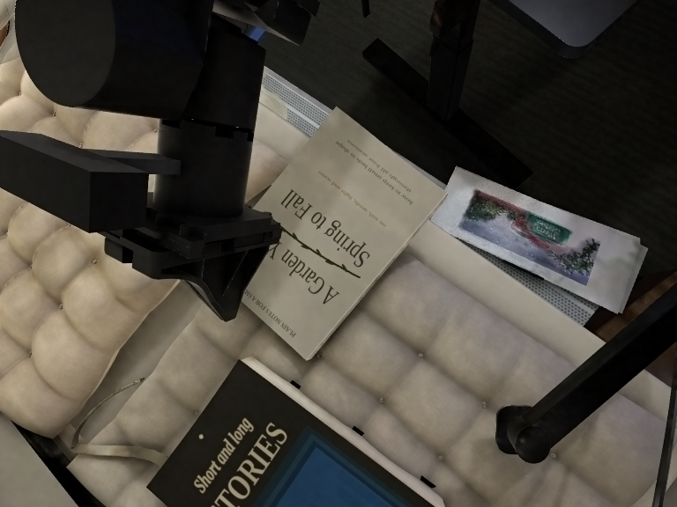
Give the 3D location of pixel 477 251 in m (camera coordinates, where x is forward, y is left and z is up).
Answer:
(0.624, -0.223, 0.004)

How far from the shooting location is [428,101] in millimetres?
1134

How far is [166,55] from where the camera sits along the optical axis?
16.8 cm

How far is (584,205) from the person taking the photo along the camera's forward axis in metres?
1.12

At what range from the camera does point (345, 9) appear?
4.501 feet

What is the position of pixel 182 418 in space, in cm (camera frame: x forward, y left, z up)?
(40.3, 16.2, -17.1)

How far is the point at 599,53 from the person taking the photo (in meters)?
1.19

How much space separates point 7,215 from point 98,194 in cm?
44.8

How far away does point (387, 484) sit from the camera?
315mm

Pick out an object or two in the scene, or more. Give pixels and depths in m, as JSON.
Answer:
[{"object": "white picture card", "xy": [469, 214], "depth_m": 0.628}, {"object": "thick book", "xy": [343, 203], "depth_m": 0.376}]

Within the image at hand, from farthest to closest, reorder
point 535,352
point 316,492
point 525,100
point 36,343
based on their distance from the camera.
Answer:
point 525,100
point 36,343
point 535,352
point 316,492

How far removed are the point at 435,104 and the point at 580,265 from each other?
0.69m

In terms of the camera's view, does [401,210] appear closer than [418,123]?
Yes

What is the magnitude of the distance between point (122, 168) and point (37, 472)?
1.342ft

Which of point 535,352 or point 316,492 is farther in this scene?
point 535,352

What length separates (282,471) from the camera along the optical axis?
330 mm

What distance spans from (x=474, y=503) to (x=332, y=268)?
0.24 meters

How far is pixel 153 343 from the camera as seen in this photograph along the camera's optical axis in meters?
0.48
